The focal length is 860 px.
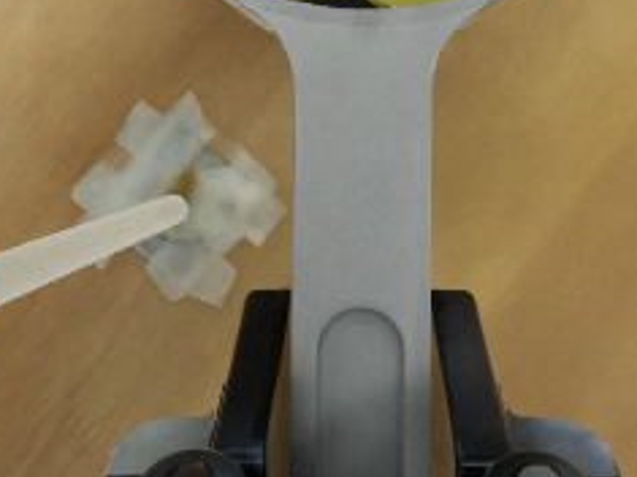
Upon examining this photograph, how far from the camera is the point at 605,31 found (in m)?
0.212

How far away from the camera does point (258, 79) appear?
0.218 meters

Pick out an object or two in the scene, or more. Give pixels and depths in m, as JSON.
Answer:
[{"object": "white stick", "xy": [4, 272], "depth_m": 0.131}]

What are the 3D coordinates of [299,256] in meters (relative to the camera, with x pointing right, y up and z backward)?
(-0.002, -0.002, -0.118)

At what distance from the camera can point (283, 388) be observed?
12.1 centimetres

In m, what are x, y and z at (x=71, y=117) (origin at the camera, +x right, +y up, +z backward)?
(-0.063, 0.032, -0.222)

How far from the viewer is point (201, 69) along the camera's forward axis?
0.219 meters

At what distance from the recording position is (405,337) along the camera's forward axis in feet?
0.389

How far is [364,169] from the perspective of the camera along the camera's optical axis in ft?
0.384

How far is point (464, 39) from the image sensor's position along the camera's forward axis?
21.4cm

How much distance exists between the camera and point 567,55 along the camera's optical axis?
0.213 meters
